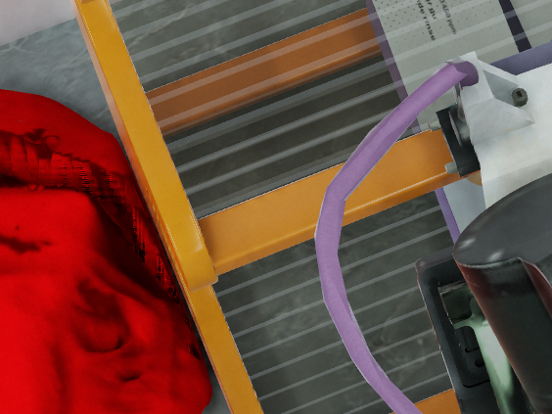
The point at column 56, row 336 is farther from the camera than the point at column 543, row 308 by 22.1 centimetres.
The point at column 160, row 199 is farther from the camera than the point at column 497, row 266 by 12.1 centimetres.
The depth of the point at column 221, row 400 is 106.2 centimetres.
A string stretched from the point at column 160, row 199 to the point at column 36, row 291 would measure 11.2 centimetres.
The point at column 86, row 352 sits 100.8 centimetres from the camera.
